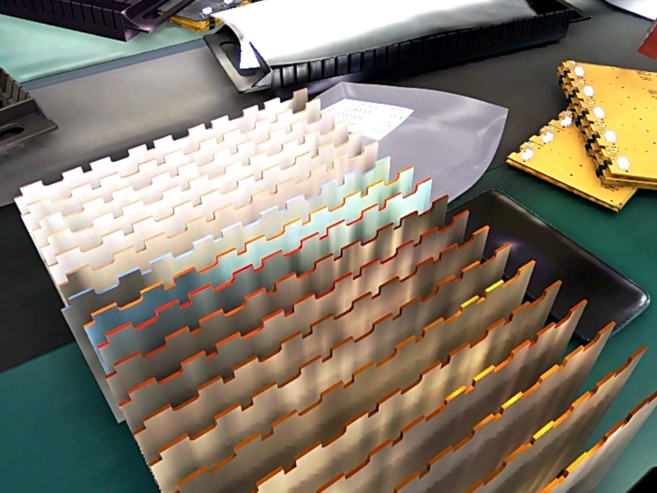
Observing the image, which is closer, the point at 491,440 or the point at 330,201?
the point at 491,440

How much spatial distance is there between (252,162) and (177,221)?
0.06m

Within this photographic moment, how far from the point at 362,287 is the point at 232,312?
0.07 m

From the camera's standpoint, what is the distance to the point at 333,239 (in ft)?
1.03

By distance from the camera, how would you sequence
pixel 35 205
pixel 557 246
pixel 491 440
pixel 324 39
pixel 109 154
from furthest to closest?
pixel 324 39, pixel 109 154, pixel 557 246, pixel 35 205, pixel 491 440

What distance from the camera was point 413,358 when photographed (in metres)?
0.27

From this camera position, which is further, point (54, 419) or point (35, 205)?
point (54, 419)

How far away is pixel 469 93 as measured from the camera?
66.0 cm

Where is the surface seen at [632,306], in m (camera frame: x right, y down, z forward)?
(0.224, 0.044, 0.421)

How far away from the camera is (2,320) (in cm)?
42.2

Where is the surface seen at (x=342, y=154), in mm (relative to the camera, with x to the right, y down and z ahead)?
(9, -60, 374)

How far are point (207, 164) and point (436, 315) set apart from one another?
0.547ft

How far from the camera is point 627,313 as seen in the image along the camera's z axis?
416 millimetres

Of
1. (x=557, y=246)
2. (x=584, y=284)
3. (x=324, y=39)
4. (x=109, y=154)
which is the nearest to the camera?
(x=584, y=284)

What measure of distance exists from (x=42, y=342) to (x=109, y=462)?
117mm

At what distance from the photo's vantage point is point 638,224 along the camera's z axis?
49.8 centimetres

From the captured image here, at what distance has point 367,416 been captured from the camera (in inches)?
9.19

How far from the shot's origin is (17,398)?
0.37 metres

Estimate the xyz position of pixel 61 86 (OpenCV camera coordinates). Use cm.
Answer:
(-30.0, -17.9, 64.1)

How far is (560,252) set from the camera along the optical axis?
459 millimetres

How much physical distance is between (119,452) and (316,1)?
1.940ft

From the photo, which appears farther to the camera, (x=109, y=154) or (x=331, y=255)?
(x=109, y=154)

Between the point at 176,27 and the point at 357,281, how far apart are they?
59.5 cm
